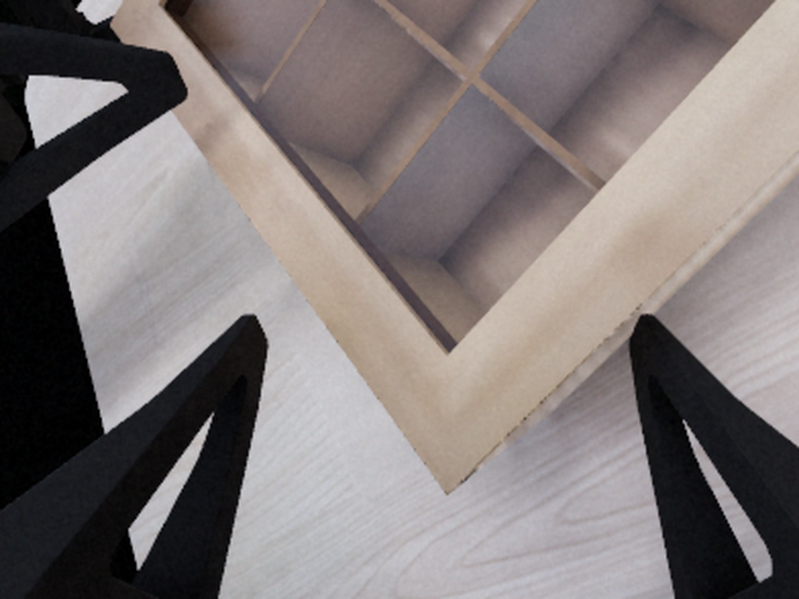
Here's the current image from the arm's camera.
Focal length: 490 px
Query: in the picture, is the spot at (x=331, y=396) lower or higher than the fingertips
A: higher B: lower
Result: B
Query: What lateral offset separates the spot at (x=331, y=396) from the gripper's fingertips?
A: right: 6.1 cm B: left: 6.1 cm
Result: B
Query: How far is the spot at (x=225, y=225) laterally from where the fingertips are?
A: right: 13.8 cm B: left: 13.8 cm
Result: B
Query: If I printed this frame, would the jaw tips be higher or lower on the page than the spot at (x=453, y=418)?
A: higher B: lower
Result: A
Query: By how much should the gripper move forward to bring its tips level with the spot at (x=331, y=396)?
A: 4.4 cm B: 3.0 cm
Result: A
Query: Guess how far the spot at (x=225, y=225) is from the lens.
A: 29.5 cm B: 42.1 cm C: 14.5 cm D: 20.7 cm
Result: A
